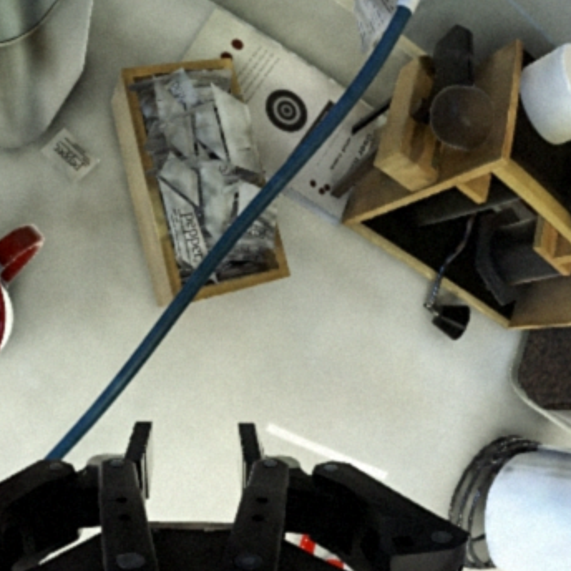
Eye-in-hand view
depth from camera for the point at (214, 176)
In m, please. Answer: roughly 0.337 m
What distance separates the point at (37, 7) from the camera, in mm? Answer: roughly 190 mm
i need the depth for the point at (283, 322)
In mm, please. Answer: roughly 435 mm
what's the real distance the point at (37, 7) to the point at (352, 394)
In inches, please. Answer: roughly 15.7 in
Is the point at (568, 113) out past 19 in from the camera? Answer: no
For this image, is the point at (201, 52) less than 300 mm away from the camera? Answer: no
